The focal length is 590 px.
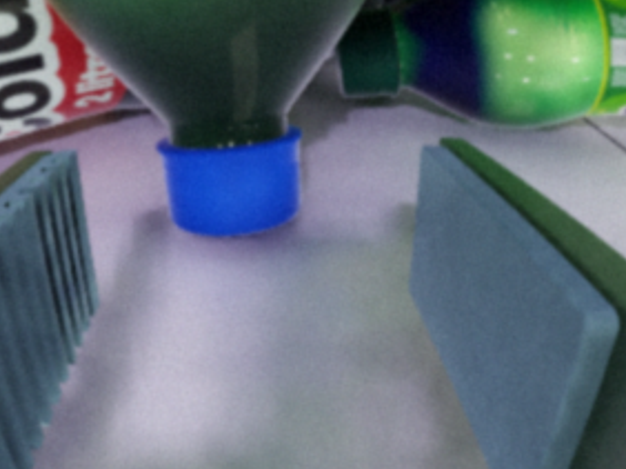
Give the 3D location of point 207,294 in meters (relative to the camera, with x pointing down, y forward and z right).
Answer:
(0.011, 0.108, -0.020)

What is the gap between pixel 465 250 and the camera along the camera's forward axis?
63 millimetres

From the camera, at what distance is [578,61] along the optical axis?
16.5 cm

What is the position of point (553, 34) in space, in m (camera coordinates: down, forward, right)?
(-0.062, 0.162, 0.074)

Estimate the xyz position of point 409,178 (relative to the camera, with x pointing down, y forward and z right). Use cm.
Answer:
(-1.5, 15.6, 2.6)

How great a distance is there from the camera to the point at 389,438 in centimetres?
8.0

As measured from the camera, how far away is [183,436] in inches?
3.08

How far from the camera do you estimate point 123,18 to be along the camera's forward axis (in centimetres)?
9.0

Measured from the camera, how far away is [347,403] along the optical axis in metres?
0.086

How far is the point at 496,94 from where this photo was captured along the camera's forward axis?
0.175 meters

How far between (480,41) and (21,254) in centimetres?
15.1

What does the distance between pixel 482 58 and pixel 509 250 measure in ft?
0.442

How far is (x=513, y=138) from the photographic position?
0.190m

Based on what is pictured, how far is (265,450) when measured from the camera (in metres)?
0.077
